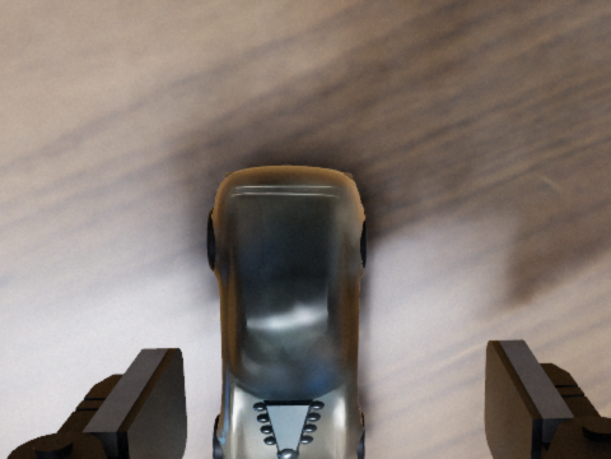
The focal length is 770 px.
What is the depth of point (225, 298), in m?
0.170
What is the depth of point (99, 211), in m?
0.179
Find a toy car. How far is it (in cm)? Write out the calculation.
Location: (280, 334)
Opposite edges: (220, 312), (358, 312)
Apparent size = 358 - 220 = 138 px
Actual size ≈ 3.1 cm
Depth = focal length × actual size / apparent size = 770 × 3.1 / 138 = 17.3 cm
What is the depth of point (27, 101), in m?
0.173
